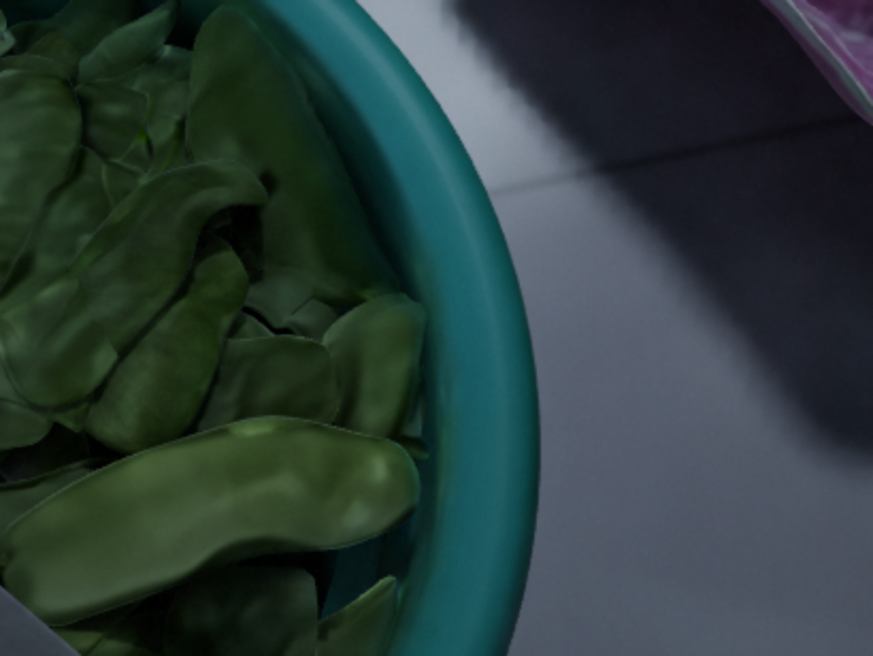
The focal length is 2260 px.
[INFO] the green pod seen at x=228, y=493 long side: 0.118 meters
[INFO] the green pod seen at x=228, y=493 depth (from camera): 0.618 meters
